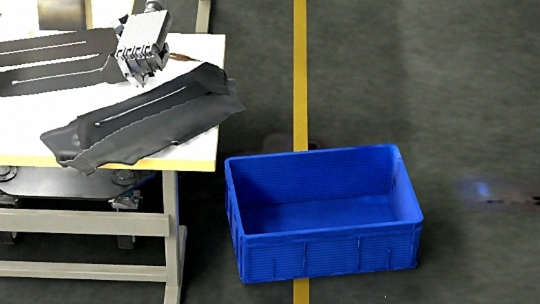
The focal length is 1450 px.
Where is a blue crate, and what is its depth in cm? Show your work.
Location: (317, 224)
Edges: (228, 221), (418, 203)
Size in the image = sqrt((418 - 228)**2 + (221 - 203)**2) = 191 px
Real size ~ 57.9 cm
Depth = focal length * real size / size in the image = 1450 * 57.9 / 191 = 439.6 cm
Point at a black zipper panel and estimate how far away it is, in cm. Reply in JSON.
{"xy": [102, 64], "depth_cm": 402.6}
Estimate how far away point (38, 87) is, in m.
3.96
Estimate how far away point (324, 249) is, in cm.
430.9
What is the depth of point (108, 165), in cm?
373.1
